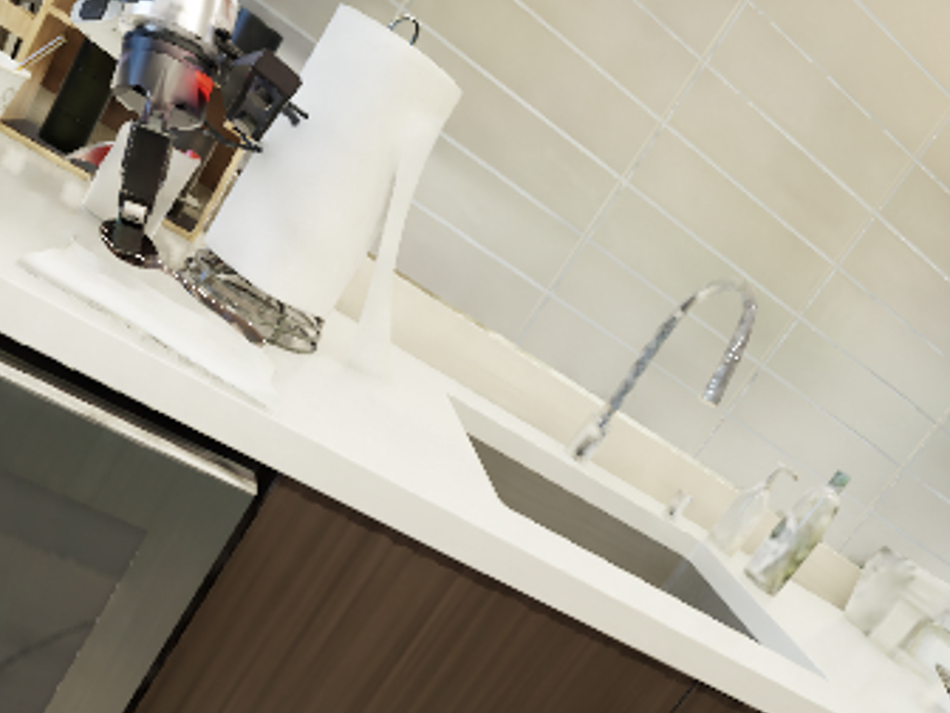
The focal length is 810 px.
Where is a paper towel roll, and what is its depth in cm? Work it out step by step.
Pixel: (312, 239)
Opposite edges: (298, 307), (439, 68)
Apparent size = √((439 - 298)² + (307 - 68)²) = 277 px
Real size ≈ 27.7 cm
Depth = focal length × real size / apparent size = 810 × 27.7 / 277 = 81.0 cm
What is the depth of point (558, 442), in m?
1.392
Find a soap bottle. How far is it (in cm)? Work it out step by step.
Pixel: (798, 530)
Opposite edges: (757, 585), (844, 472)
Apparent size = √((844 - 757)² + (585 - 472)²) = 143 px
Real size ≈ 22.5 cm
Depth = focal length × real size / apparent size = 810 × 22.5 / 143 = 127.4 cm
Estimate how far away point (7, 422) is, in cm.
58.1
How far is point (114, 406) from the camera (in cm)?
63.4
